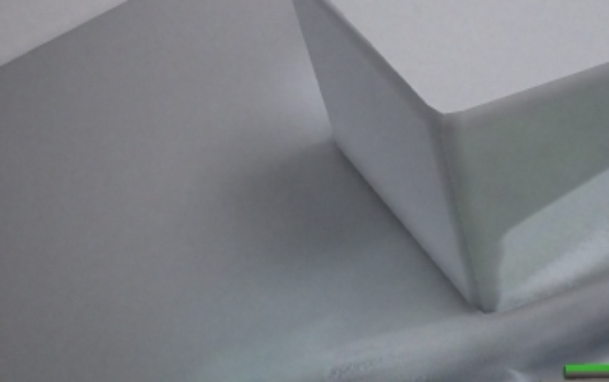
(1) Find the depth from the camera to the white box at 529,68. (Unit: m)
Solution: 1.129 metres
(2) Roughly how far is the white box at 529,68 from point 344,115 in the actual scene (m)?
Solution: 0.240 metres
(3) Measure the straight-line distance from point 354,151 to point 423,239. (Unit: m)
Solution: 0.112 metres
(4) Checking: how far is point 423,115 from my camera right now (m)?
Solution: 1.132 metres
